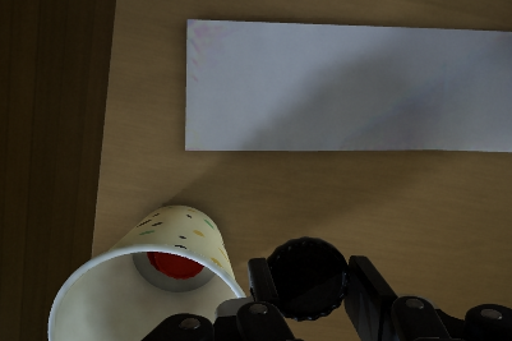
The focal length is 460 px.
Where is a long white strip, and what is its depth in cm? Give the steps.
Pixel: (231, 67)
Opposite edges: (377, 150), (378, 26)
Span in pixels = sqrt((378 - 377)^2 + (150 - 26)^2) = 124 px
Physical span ≈ 7.3 cm
Depth = focal length * physical span / span in pixels = 460 * 7.3 / 124 = 27.1 cm
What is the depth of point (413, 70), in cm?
28.2
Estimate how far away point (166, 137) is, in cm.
28.9
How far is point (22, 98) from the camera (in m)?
0.98
